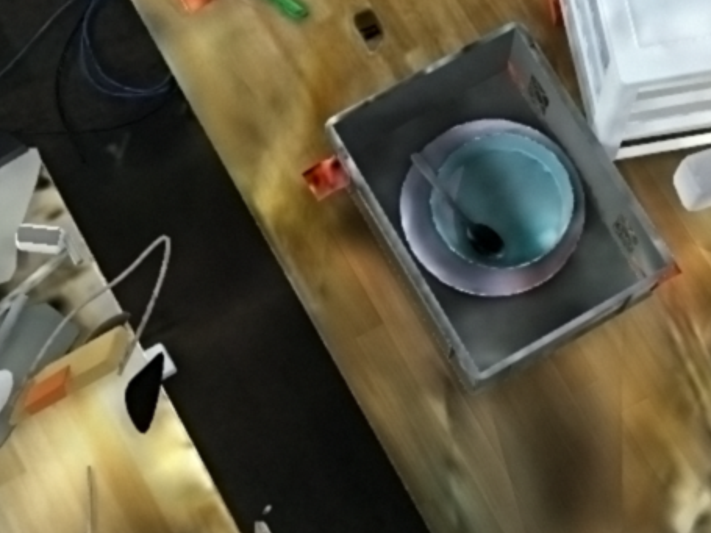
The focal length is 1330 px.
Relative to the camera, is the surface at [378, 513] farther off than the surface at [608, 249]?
yes
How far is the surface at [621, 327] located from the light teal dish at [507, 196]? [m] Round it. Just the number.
0.2
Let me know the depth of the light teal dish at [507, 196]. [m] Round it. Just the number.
1.8
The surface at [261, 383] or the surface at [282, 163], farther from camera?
surface at [261, 383]
